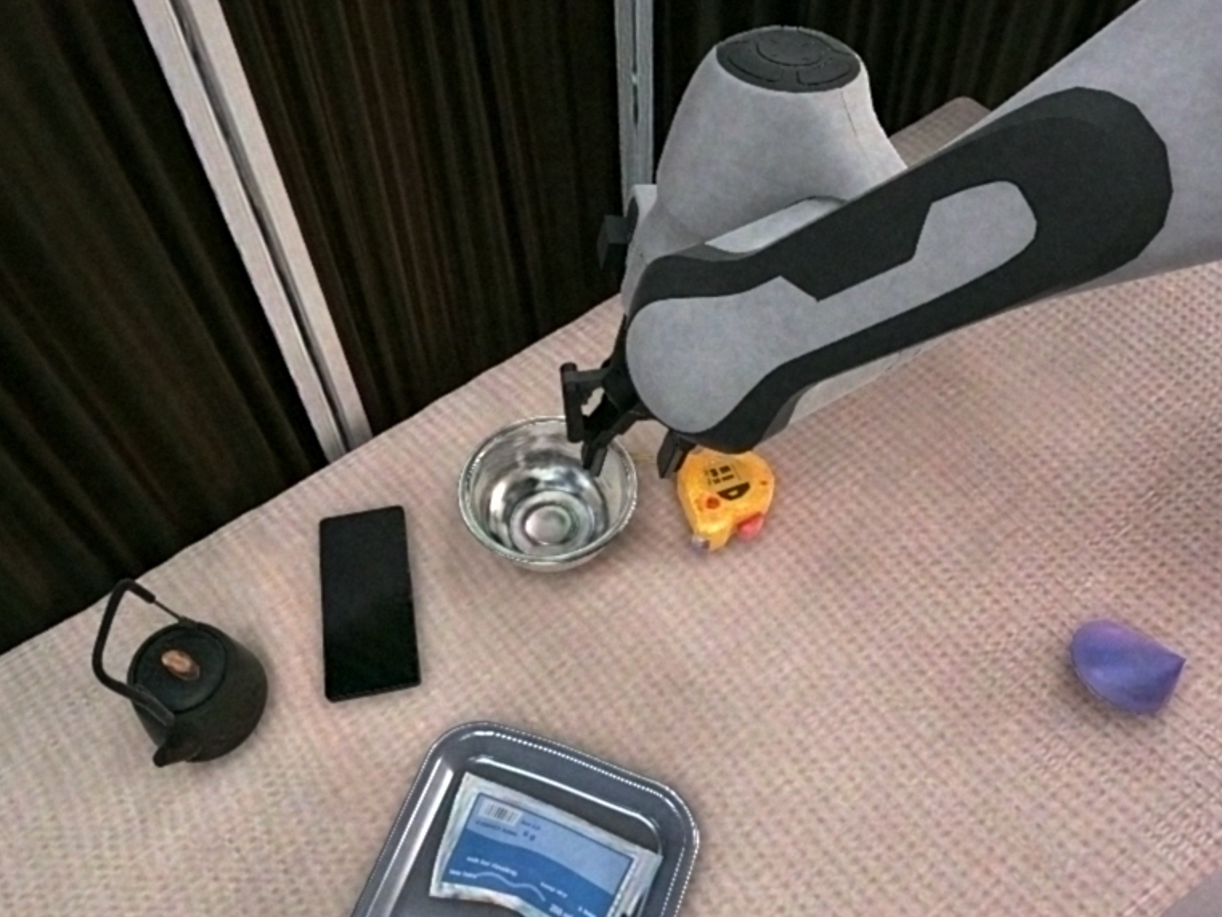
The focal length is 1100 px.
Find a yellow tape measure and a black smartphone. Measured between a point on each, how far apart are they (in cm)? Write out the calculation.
Yellow tape measure: pixel (734, 497), depth ≈ 82.6 cm
Black smartphone: pixel (358, 612), depth ≈ 83.8 cm
Difference in the image plane ≈ 29.7 cm
Depth difference = 83.8 − 82.6 = 1.2 cm
Distance = √(difference in the image plane² + depth difference²) = √(29.7² + 1.2²) = 29.7 cm
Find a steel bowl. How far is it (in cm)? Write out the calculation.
Location: (511, 513)
Opposite edges: (467, 459), (624, 526)
Size in pixels = √((624 − 467)² + (526 − 459)²) = 171 px
Actual size ≈ 13.4 cm
Distance = focal length × actual size ÷ size in pixels = 1100 × 13.4 ÷ 171 = 86.2 cm
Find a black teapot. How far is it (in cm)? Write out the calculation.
Location: (215, 725)
Opposite edges: (144, 729), (204, 623)
Size in pixels = √((204 − 144)² + (729 − 623)²) = 122 px
Actual size ≈ 8.4 cm
Distance = focal length × actual size ÷ size in pixels = 1100 × 8.4 ÷ 122 = 75.7 cm
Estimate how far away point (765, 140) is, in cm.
52.6
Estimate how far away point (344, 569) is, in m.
0.861
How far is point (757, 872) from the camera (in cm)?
70.7
